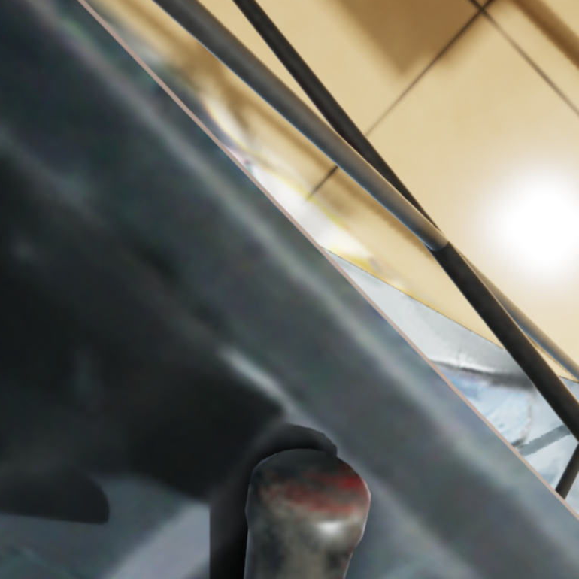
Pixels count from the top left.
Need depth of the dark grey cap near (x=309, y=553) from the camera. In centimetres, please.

11.0

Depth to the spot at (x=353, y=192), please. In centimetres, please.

62.5

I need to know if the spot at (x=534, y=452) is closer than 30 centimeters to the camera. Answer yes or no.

no

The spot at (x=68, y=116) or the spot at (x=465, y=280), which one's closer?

spot at (x=68, y=116)

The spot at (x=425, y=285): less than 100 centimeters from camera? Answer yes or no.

yes

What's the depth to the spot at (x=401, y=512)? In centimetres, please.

13.1

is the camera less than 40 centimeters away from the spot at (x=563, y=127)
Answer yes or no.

no

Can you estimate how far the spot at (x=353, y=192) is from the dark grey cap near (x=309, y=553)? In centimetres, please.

53.0

